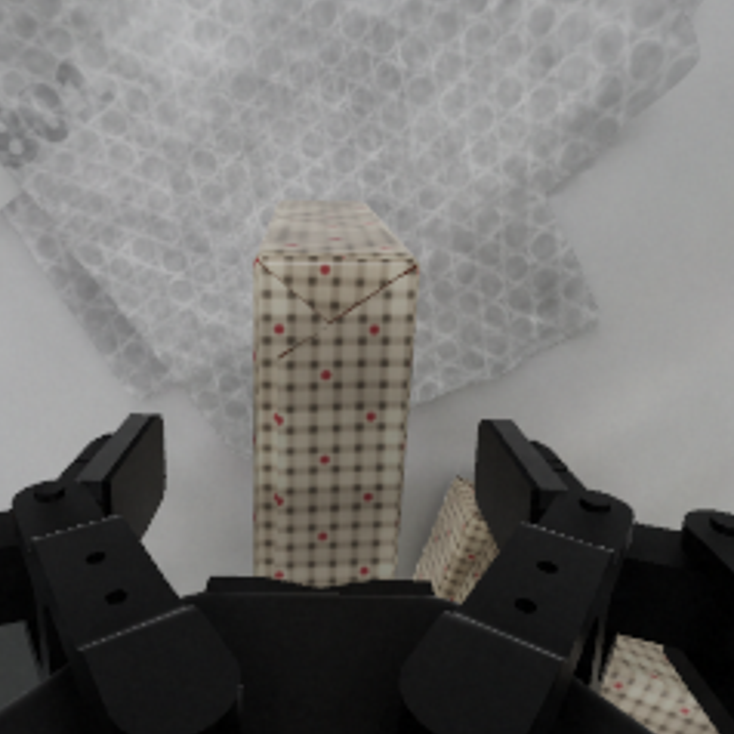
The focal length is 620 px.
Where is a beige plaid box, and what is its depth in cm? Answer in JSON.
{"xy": [306, 374], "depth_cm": 11.7}
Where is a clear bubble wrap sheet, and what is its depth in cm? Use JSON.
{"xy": [149, 377], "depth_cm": 23.0}
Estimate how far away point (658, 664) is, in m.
0.160
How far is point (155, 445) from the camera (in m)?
0.142
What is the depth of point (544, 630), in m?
0.067
